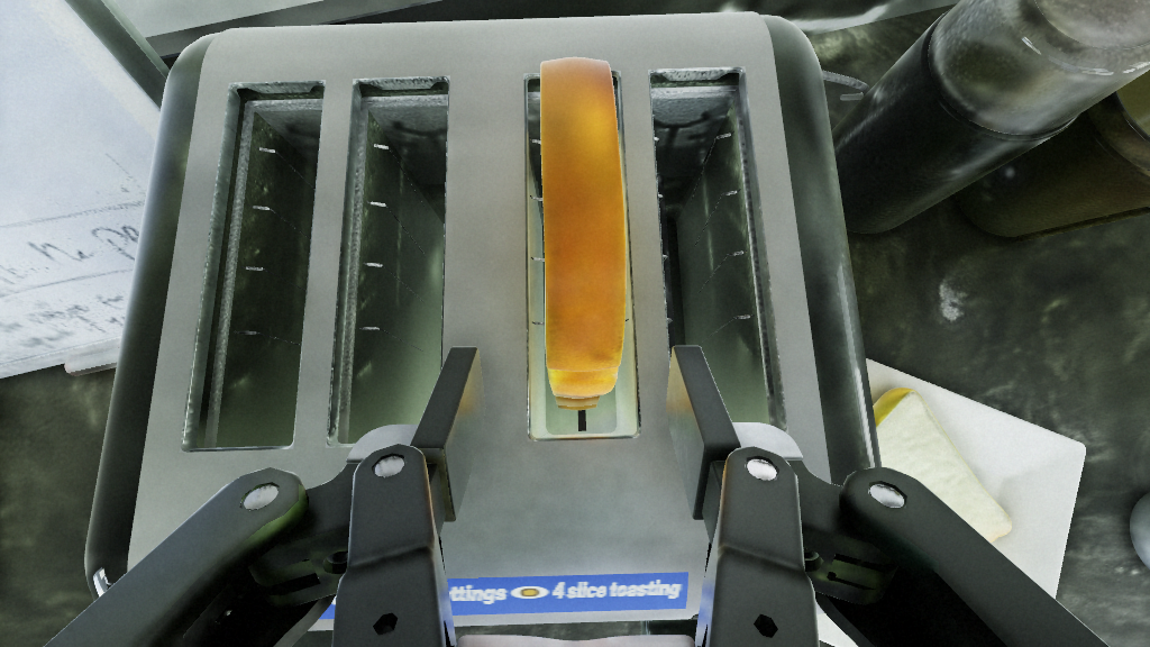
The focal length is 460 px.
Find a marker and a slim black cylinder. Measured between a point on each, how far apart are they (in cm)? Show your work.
Marker: at (81, 364), depth ≈ 33.3 cm
Slim black cylinder: at (923, 156), depth ≈ 26.8 cm
Gap in the image plane ≈ 57.0 cm
Depth gap = 33.3 − 26.8 = 6.5 cm
Distance = √(gap in the image plane² + depth gap²) = √(57.0² + 6.5²) = 57.4 cm
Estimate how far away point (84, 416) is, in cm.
33.9
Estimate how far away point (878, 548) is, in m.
0.071
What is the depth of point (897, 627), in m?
0.078
